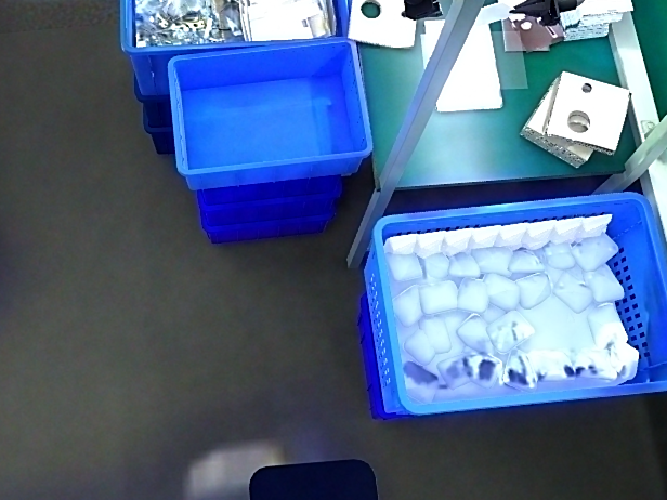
Operator: the depth at the flat rectangular sheet at (484, 97)? Report lengths in metres.
Robot: 2.24 m
Operator: how wide the empty blue bin at (321, 84) is? Report lengths in metres.
Robot: 0.49 m
Operator: Estimate how far from the lens the beige holed card at (388, 27) is. Report lengths in metres.
Robot: 2.32 m
Operator: Is the empty blue bin at (321, 84) or is the blue slotted basket at (645, 275) the farther one from the camera?
Robot: the empty blue bin
